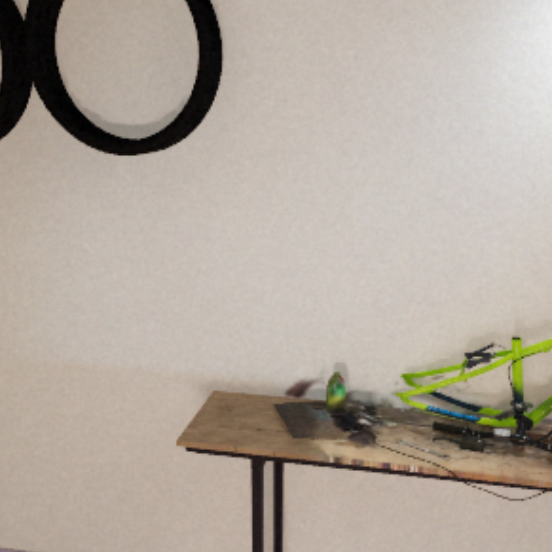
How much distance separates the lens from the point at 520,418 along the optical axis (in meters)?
2.160

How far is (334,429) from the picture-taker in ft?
7.335

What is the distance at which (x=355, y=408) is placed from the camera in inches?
96.06

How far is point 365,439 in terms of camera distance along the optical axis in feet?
7.125

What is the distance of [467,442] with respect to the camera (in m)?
2.124
